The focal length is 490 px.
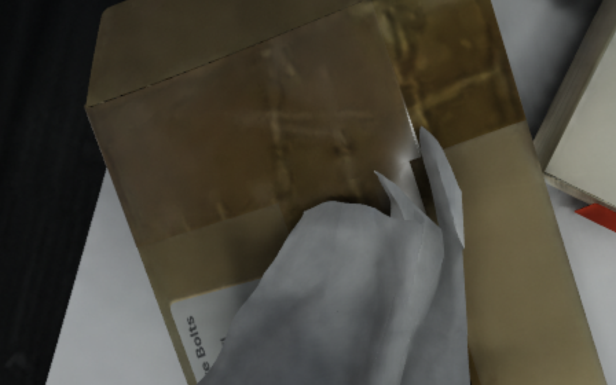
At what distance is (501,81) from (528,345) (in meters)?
0.097

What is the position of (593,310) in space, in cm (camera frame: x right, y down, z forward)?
(14.1, 5.9, 22.4)

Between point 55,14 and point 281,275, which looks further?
point 55,14

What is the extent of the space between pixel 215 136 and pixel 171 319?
76 millimetres

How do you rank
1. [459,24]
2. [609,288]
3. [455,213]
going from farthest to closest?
[609,288]
[459,24]
[455,213]

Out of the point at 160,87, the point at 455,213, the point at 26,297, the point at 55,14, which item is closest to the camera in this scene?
the point at 455,213

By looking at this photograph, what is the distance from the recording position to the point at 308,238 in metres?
0.166

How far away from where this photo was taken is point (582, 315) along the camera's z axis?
0.171 meters

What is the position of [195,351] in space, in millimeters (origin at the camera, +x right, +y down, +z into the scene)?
(-42, 62, 207)

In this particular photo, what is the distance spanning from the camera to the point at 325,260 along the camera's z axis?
16.0 cm

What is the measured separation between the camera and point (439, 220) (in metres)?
0.160

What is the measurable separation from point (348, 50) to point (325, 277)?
2.99 inches

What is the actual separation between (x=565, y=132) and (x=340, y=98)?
0.091m

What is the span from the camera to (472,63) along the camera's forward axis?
0.162 m

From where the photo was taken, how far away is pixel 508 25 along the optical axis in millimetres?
213

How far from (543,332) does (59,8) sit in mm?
1091

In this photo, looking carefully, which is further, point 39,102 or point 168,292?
point 39,102

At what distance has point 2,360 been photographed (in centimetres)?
114.5

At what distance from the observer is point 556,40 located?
0.210m

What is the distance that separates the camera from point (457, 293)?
0.137 metres

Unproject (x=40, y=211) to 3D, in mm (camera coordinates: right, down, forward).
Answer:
(-518, 32, 1083)

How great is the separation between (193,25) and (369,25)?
0.220 feet

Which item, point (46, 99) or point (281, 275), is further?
point (46, 99)
